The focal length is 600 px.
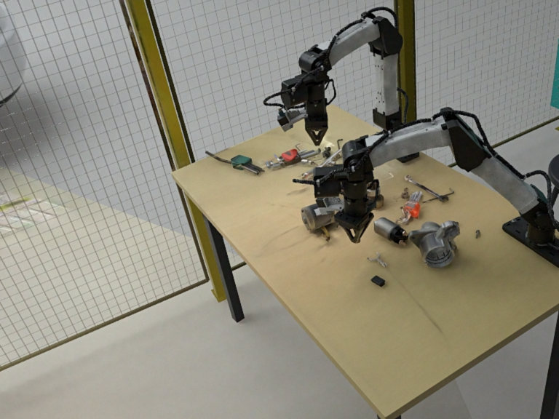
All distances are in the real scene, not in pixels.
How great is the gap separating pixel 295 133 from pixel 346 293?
2.786ft

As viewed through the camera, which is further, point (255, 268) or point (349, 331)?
point (255, 268)

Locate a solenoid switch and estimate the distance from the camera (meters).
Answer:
[391, 230], 1.592 meters

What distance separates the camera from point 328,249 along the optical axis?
1.636 metres

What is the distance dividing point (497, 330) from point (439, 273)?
21.9cm

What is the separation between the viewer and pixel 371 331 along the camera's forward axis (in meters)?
1.383

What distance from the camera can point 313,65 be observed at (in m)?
1.638

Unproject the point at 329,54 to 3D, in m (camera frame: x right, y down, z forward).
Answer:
(0.137, -0.424, 1.637)

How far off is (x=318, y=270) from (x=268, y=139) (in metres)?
0.747

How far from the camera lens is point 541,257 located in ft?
4.887

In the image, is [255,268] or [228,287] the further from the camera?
[228,287]

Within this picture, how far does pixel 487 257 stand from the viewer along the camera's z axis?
1517 mm

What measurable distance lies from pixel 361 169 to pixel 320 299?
0.354 m

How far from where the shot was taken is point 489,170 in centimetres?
136.6

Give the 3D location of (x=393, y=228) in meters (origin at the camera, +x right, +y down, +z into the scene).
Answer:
(0.304, 0.049, 1.593)

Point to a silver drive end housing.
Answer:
[439,244]

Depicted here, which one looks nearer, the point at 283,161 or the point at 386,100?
the point at 386,100

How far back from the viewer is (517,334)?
1.330 meters

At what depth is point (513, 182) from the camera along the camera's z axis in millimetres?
1388
